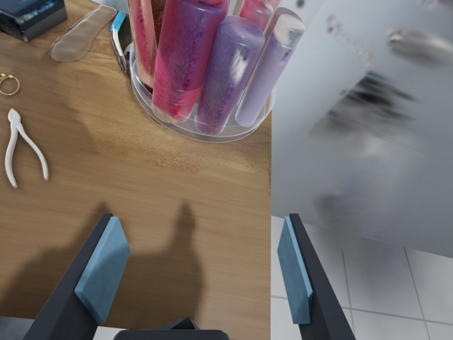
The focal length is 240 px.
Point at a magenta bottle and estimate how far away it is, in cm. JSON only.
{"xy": [177, 73], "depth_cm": 24.2}
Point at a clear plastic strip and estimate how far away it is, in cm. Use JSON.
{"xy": [77, 47], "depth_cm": 34.4}
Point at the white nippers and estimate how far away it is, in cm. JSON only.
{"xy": [16, 122], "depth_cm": 26.4}
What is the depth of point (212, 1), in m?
0.193
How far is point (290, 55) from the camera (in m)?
0.244
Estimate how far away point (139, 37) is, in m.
0.252
